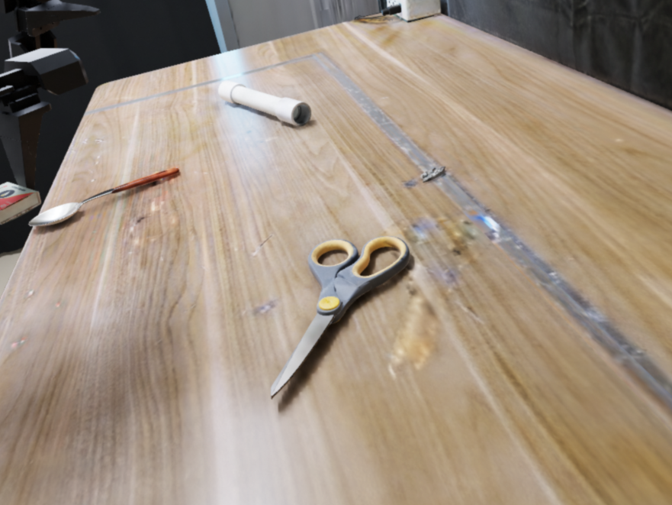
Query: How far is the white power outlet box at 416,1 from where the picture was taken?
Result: 1.236 m
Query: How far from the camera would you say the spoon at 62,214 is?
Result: 0.748 m
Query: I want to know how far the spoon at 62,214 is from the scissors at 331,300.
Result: 0.439 m
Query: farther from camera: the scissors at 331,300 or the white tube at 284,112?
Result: the white tube
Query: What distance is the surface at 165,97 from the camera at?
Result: 1.130 m
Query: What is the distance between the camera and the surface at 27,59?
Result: 0.449 m
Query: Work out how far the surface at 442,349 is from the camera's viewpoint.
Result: 0.441 m
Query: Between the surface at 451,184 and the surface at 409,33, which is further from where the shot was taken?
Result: the surface at 409,33
